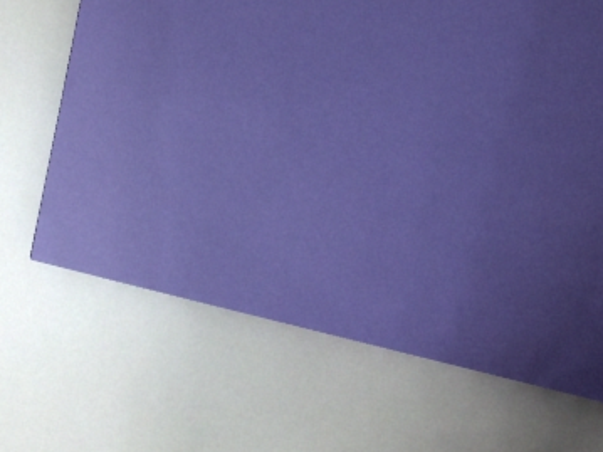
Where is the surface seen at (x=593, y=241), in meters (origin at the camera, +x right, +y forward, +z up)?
(0.038, 0.106, -0.002)

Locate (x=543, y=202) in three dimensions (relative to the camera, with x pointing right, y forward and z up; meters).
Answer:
(0.031, 0.103, 0.003)

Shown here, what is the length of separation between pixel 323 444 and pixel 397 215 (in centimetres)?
4.2

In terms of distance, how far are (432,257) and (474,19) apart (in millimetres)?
31

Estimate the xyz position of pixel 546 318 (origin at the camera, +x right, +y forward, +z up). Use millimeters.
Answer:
(33, 112, -13)

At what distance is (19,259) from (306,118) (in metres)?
0.04

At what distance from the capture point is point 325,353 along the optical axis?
0.12 m

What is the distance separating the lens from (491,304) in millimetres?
110

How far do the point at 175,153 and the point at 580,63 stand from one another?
4.9cm

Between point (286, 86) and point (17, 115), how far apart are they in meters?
0.03

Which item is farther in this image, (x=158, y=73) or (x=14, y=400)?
(x=14, y=400)

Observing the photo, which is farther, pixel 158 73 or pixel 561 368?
pixel 561 368

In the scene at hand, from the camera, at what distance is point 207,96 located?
0.304 ft

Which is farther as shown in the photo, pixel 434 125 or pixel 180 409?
pixel 180 409

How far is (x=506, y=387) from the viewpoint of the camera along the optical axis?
0.12 metres

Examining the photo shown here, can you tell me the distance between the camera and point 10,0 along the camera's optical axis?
89 mm

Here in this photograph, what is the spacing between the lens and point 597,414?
124 millimetres

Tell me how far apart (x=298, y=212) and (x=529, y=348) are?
0.131 ft

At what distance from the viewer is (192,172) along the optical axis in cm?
9.7

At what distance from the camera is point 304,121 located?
9.5 centimetres

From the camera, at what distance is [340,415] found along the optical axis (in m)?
0.12
